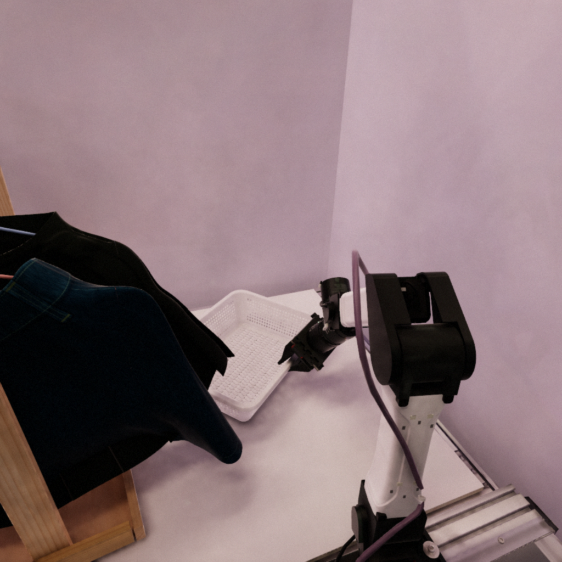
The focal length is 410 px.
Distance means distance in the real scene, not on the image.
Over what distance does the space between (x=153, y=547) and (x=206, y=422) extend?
220 millimetres

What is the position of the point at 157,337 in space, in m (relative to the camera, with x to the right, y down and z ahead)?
(-0.159, 0.073, 0.527)

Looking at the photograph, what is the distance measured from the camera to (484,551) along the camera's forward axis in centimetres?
62.9

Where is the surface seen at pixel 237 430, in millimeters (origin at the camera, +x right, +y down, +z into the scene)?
(-87, 297, 809)

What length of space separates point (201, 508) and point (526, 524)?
53.2 cm

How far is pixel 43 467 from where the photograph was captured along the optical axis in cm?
53.5

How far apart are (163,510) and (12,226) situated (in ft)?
1.62

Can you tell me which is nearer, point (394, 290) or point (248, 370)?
point (394, 290)

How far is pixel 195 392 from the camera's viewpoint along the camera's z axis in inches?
22.60

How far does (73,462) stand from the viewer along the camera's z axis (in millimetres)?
574

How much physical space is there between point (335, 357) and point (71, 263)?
66.4 centimetres

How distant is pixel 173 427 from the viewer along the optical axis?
62.8 centimetres

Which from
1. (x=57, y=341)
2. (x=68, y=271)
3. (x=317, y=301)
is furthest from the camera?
(x=317, y=301)

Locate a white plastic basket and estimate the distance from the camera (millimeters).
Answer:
(247, 346), 1026 millimeters

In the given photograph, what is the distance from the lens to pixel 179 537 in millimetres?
634

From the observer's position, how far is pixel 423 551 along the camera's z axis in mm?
612

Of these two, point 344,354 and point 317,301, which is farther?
point 317,301

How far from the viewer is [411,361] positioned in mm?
410
